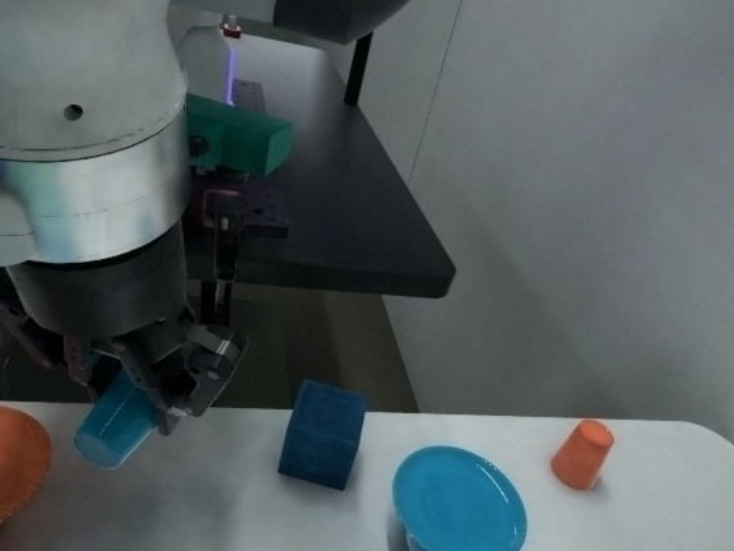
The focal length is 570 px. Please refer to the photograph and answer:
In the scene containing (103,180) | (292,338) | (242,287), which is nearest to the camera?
(103,180)

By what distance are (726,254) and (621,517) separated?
0.337 m

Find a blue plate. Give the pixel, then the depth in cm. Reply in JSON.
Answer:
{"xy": [456, 514], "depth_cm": 40.1}

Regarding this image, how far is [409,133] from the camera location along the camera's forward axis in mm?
1772

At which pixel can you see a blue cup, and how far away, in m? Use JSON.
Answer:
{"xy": [134, 408], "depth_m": 0.336}

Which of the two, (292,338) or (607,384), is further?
(292,338)

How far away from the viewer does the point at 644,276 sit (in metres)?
0.766

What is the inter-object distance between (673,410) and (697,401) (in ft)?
0.127

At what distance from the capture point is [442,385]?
1362mm

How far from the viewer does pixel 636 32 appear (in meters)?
0.824

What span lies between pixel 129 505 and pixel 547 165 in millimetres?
864

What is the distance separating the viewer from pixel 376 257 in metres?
0.536

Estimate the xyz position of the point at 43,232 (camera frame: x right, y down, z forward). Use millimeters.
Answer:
(-112, -15, 198)

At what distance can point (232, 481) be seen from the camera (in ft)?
1.415

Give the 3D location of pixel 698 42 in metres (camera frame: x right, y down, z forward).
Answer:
(0.415, -0.291, 0.713)

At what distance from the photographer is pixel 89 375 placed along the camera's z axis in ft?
1.080

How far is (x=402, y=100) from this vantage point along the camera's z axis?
1879 millimetres

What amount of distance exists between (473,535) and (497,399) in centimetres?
74.4

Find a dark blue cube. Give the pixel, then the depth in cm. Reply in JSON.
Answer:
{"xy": [314, 443], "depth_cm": 42.5}

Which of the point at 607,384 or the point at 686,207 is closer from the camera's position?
the point at 686,207
